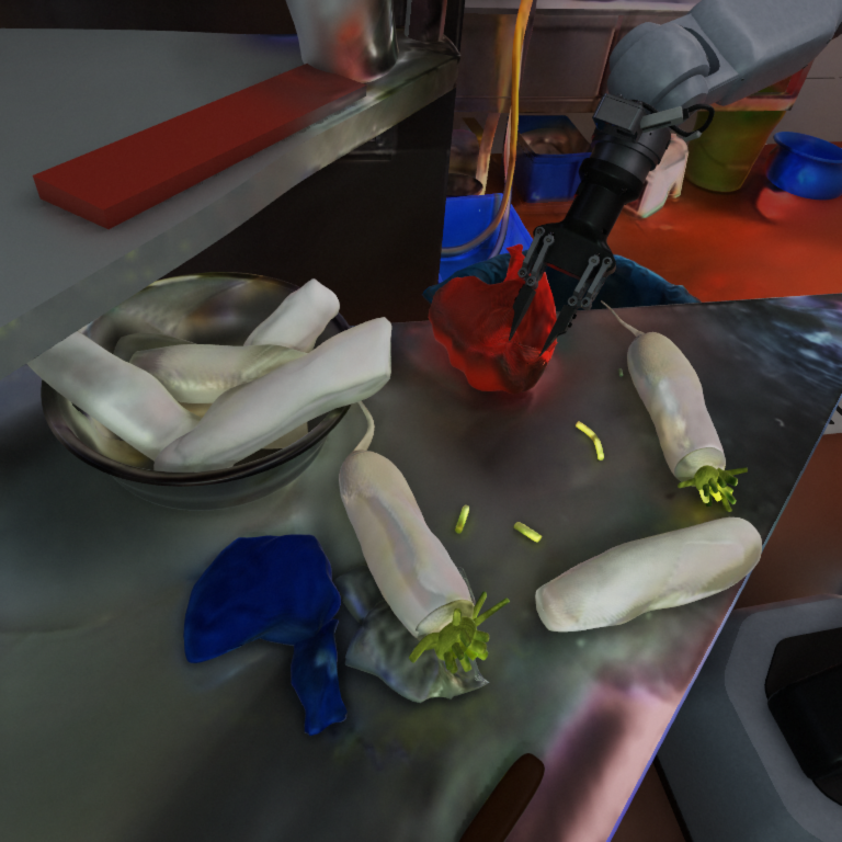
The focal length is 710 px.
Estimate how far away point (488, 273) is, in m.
1.511
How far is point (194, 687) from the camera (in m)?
0.606
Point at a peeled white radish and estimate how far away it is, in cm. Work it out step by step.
Position in the image: (633, 583)
Edge pixels: (537, 610), (761, 540)
Span in the image = √((761 − 537)² + (610 − 540)²) = 235 px
Actual span ≈ 23.2 cm
Distance from the camera = focal length × actual span / span in the image = 710 × 23.2 / 235 = 70.1 cm
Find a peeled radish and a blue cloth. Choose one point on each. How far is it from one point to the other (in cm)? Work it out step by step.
Peeled radish: pixel (331, 363), depth ≈ 67.4 cm
Blue cloth: pixel (232, 596), depth ≈ 64.8 cm
Gap across the image ≈ 23.2 cm
Depth gap = 67.4 − 64.8 = 2.6 cm
Distance = √(gap across the image² + depth gap²) = √(23.2² + 2.6²) = 23.3 cm
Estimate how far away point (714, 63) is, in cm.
72.6
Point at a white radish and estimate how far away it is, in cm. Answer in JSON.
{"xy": [445, 614], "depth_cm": 57.4}
